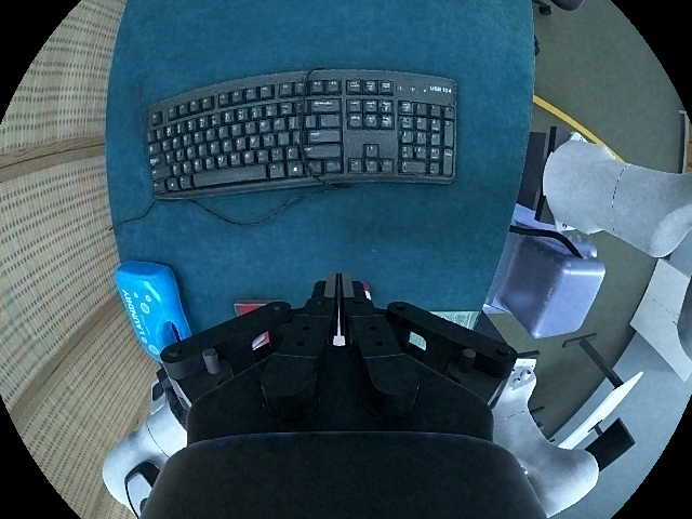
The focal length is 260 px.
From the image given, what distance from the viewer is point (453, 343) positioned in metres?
0.082

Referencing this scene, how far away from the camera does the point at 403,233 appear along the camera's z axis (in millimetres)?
366

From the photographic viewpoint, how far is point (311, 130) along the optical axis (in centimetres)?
28.9

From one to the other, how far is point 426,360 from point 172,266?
0.440 metres

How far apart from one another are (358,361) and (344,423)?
0.080 ft

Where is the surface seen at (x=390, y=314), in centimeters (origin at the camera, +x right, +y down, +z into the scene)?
(1.9, 2.3, 10.5)

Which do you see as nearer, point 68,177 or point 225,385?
point 225,385

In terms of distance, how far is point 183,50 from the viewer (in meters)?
0.230

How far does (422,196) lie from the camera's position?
34.4 cm

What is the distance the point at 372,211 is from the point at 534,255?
0.417 metres

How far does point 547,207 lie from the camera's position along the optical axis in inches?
13.28

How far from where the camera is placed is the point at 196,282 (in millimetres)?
391

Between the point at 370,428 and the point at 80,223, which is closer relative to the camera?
the point at 370,428

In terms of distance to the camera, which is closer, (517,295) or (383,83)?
(383,83)

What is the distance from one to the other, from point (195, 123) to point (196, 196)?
4.12 inches

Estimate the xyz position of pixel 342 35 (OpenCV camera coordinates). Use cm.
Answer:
(-0.5, -29.4, 24.4)

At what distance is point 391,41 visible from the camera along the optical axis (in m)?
0.249
